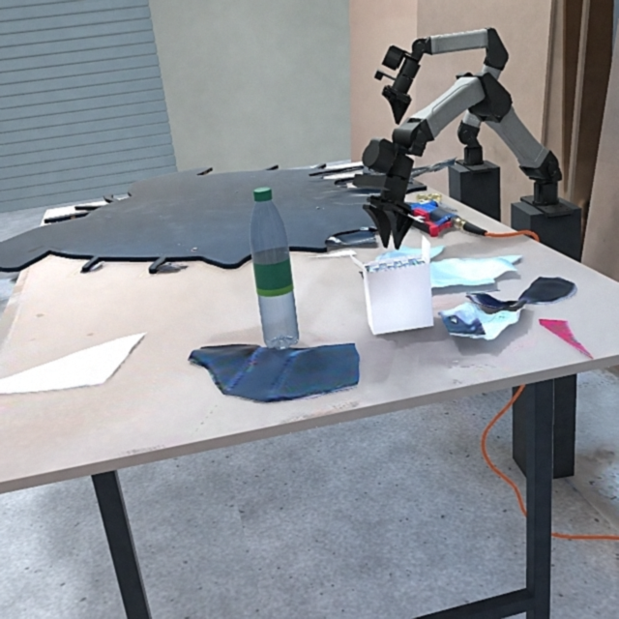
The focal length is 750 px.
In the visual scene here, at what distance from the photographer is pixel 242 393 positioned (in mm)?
1184

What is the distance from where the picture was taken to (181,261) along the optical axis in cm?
189.0

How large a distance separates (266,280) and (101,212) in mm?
1371

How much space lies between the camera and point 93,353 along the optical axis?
139.8 centimetres

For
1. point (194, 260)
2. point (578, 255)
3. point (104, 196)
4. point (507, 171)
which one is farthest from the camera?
point (507, 171)

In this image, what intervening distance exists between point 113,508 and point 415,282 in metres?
0.659

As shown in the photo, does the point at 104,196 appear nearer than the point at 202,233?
No

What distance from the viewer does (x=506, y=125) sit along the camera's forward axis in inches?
72.26

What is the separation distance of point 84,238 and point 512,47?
82.98 inches

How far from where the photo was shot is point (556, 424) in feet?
7.219

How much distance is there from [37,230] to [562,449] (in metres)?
1.734

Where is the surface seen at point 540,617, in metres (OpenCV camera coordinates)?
(0.505, 0.675, 1.638)

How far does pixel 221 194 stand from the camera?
8.264ft

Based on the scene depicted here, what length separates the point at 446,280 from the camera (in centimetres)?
152.4

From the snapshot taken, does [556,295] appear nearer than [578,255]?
Yes

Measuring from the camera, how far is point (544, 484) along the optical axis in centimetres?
151.2

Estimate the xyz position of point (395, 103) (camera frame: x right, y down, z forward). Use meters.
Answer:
(0.291, -0.698, 2.539)

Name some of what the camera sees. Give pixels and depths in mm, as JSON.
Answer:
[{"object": "dark blue fabric offcut", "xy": [340, 369], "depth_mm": 1227}, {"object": "dark scrap", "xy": [541, 295], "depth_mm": 1429}, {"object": "crumpled scrap", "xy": [466, 324], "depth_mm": 1273}, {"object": "white triangular offcut", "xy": [73, 375], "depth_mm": 1314}, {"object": "clear bottle", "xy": [281, 285], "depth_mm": 1275}, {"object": "large pale blue scrap", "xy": [476, 274], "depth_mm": 1566}]
